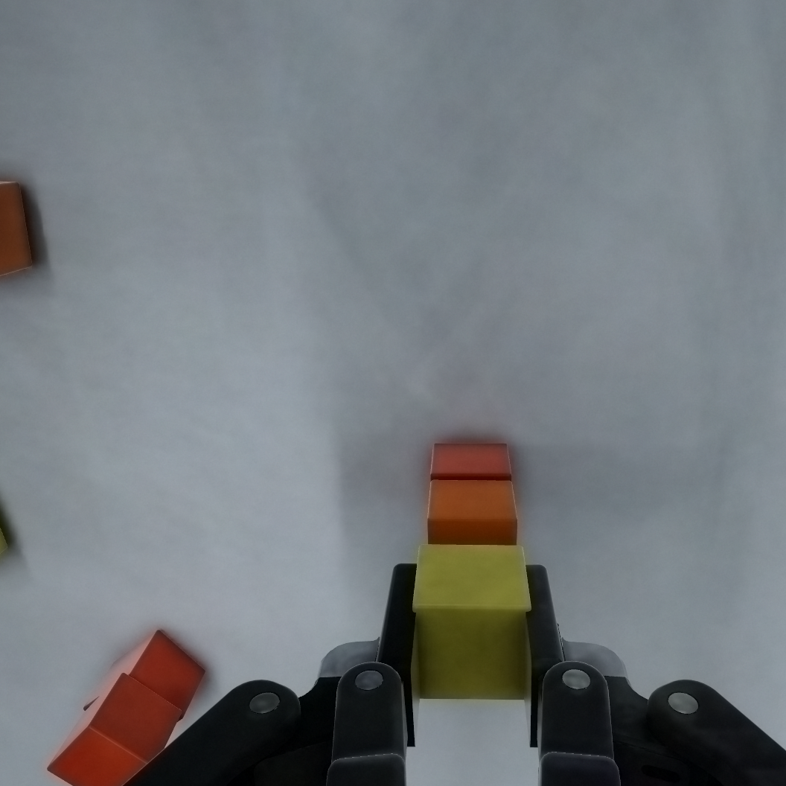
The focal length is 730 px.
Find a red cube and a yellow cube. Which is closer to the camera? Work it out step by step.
Red cube: at (459, 466), depth: about 23.3 cm
Yellow cube: at (467, 586), depth: about 16.2 cm
Comparison: 16.2 < 23.3
Closer to the camera: yellow cube
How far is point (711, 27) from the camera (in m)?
0.21
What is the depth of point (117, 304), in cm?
23.5
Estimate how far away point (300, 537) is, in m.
0.27
